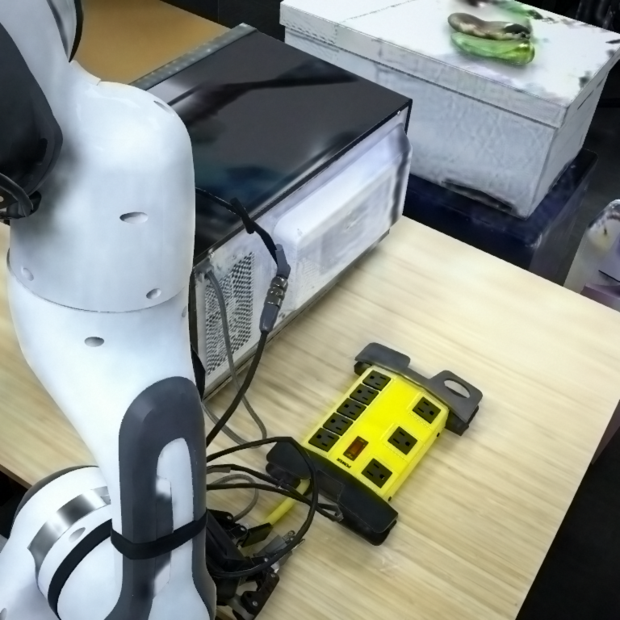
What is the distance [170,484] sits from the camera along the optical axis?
1.750 ft

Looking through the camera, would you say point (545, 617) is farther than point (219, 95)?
Yes

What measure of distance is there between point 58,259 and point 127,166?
67 millimetres

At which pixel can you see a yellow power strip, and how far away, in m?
(366, 432), 1.005 m

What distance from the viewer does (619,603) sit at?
6.051 feet

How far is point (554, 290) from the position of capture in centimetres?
126.2

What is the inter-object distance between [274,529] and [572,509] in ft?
4.120

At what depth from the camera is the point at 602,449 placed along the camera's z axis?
2.043m

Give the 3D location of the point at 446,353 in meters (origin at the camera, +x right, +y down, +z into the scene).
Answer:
(0.187, 0.059, 1.160)

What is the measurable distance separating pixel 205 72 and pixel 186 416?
72.1 centimetres

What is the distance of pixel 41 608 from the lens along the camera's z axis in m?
0.651

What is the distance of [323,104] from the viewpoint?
1.096 meters

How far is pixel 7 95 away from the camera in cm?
37.9

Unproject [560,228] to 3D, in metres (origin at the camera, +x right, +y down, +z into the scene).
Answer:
(0.479, -0.155, 1.625)

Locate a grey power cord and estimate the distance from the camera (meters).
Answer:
(219,295), 0.900 meters

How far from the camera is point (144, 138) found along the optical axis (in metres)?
0.451

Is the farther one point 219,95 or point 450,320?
point 450,320

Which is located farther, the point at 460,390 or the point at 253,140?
the point at 460,390
